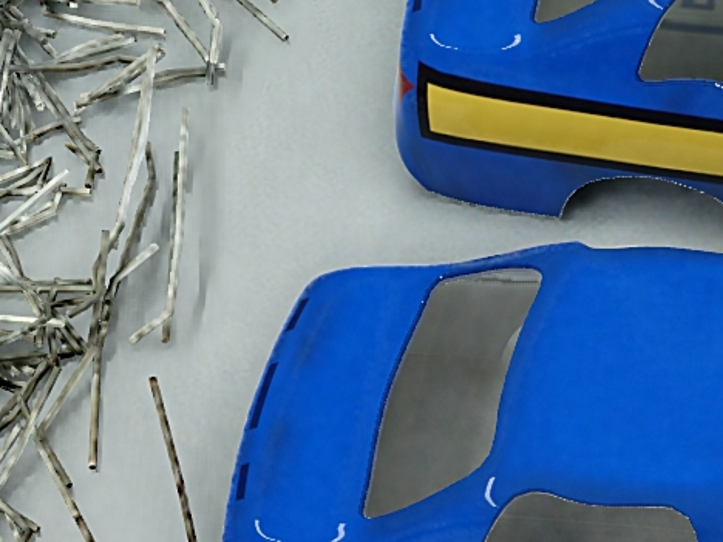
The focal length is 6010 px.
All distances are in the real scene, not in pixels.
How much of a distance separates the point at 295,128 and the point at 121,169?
0.02m

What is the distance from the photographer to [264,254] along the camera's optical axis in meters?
0.70

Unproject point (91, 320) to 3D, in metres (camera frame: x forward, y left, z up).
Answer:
(0.691, 0.031, -0.006)

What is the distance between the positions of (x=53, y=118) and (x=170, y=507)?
0.200 ft

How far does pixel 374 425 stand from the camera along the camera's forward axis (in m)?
0.65

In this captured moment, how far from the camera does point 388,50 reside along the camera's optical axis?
71.5 centimetres

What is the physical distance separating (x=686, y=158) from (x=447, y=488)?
2.47 inches

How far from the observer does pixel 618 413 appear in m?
0.63

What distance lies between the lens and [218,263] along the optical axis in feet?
2.29

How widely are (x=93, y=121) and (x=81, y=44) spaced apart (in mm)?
12

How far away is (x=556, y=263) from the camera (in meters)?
0.65

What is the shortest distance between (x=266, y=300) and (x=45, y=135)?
39mm

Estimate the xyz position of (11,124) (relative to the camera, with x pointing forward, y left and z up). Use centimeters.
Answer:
(71.1, 4.1, 1.7)

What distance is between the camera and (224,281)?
697mm

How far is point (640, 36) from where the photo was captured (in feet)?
2.20

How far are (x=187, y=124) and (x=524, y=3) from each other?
0.04 m

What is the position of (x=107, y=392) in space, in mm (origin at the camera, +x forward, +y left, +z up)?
(690, 29, -14)

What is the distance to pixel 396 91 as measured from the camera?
2.273 feet
